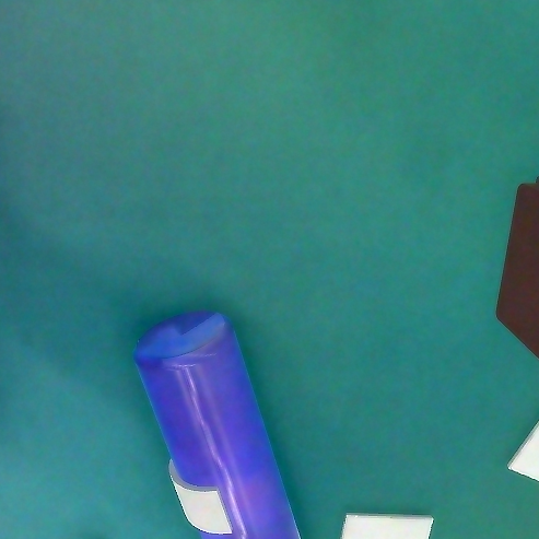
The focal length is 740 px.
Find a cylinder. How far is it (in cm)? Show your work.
Pixel: (231, 453)
Edge pixels: (170, 474), (269, 443)
Apparent size = sqrt((269 - 170)**2 + (474 - 443)**2) = 104 px
True size ~ 1.9 cm
Depth = focal length * true size / apparent size = 740 * 1.9 / 104 = 13.5 cm
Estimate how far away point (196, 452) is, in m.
0.128
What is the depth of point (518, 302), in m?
0.097
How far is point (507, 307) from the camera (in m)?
0.099
